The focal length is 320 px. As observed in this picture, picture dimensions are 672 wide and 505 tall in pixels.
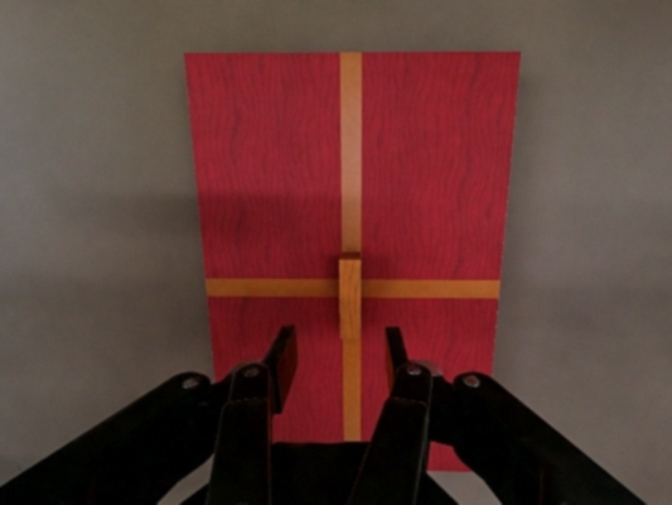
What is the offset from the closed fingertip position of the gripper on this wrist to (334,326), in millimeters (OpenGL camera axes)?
(-4, -12, -91)

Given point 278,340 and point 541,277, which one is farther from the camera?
point 541,277

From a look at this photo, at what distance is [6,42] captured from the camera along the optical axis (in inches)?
10.83

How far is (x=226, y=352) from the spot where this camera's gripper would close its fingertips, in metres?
0.141

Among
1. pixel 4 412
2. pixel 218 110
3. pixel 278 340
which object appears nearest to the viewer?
pixel 278 340

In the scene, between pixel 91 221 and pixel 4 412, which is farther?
pixel 4 412

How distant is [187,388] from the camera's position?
107 mm

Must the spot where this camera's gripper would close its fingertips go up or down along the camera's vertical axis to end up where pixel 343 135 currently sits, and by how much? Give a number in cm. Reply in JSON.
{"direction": "up", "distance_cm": 12.5}

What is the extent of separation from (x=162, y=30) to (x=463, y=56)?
0.747ft

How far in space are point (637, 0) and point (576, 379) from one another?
0.311m

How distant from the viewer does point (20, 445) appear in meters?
0.353

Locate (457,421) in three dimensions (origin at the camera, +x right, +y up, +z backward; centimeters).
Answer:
(3.9, -5.3, -9.9)

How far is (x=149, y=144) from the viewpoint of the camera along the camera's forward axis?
280mm

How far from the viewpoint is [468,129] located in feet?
0.700

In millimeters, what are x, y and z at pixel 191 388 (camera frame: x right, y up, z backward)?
(-45, -43, -107)

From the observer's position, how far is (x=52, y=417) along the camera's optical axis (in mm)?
343

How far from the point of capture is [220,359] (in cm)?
26.5

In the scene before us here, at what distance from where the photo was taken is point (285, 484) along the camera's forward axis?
74mm

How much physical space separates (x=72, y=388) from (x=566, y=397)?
473 millimetres

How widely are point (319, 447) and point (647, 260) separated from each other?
0.325 meters

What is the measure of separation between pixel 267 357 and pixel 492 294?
0.179 metres

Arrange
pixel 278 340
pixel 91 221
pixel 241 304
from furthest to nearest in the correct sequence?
pixel 91 221
pixel 241 304
pixel 278 340

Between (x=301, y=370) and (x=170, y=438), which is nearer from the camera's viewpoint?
(x=170, y=438)

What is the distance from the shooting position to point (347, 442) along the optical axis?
0.283 ft

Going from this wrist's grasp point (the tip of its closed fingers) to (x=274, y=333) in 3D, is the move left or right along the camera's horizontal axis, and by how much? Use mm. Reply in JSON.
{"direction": "left", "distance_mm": 51}

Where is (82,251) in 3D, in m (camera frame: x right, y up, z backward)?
(-0.221, 0.001, -0.305)

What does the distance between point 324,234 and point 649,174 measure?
10.58 inches
